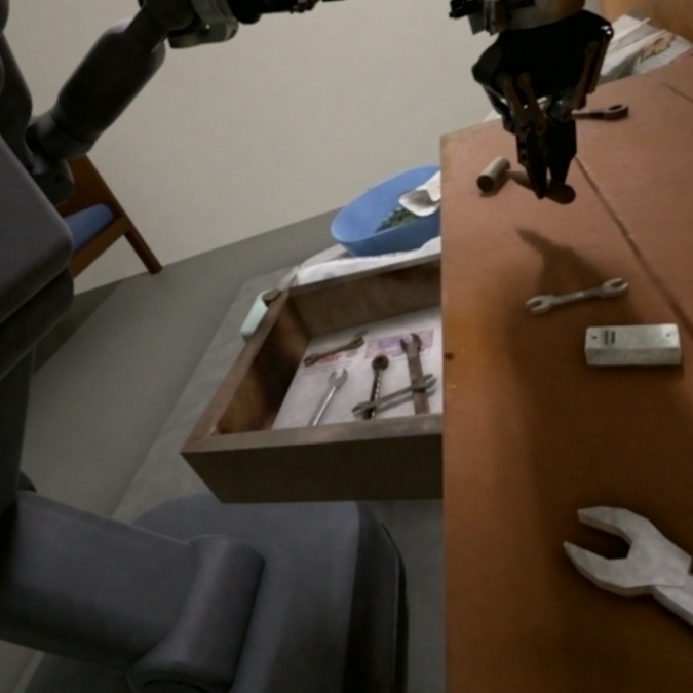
Measured from the camera, the large brown spanner at column 415, row 372 is 54.3 centimetres away.
To grasp the small rectangular box, the gripper must open about 2.3 centimetres.
The camera sees the small spanner at column 608, row 287 at a depth of 35.2 centimetres.
The vector from the small rectangular box at column 638, row 346 to the grey spanner at column 657, row 554 has a length of 11.8 centimetres.
Between the small rectangular box and the grey spanner at column 657, row 554, the greater distance from the camera belongs to the small rectangular box.
